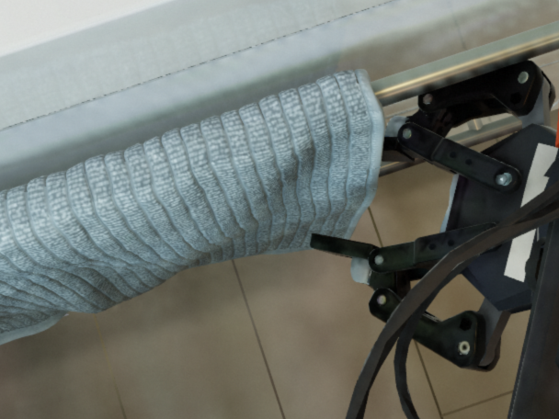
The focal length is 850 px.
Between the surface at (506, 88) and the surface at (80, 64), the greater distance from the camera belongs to the surface at (506, 88).
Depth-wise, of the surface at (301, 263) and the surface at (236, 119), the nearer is the surface at (236, 119).
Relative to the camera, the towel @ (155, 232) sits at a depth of 15.8 inches.
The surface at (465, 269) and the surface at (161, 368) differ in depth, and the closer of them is the surface at (465, 269).
